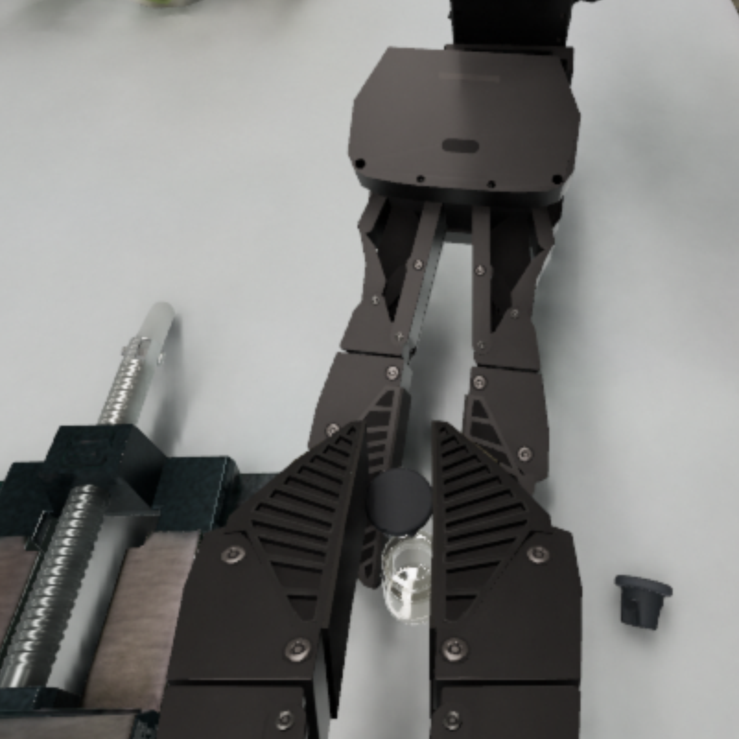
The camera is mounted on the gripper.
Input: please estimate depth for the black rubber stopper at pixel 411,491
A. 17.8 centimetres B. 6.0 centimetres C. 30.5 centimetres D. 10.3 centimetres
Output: A
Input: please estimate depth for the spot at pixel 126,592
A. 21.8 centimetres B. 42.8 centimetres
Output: A
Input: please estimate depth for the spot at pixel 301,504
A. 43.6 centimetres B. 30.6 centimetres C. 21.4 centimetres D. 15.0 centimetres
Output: D
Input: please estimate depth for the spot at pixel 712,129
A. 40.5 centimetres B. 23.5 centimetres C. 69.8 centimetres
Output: A
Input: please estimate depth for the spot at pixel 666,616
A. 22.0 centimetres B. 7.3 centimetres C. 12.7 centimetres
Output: A
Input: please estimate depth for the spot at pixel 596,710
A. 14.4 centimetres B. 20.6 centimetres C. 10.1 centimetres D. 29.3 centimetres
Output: B
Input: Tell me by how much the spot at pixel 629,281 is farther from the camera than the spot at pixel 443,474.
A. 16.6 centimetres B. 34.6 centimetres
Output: A
